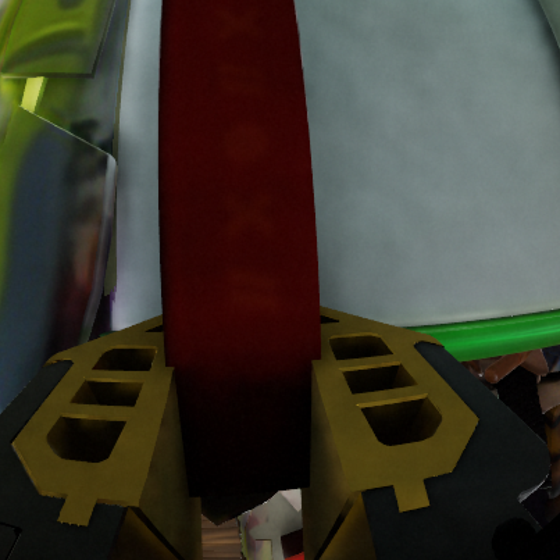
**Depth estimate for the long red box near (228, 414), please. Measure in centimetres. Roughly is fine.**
7

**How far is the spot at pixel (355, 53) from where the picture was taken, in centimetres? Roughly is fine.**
14

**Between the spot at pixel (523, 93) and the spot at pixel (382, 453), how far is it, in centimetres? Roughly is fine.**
17

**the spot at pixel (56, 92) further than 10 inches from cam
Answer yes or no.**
no

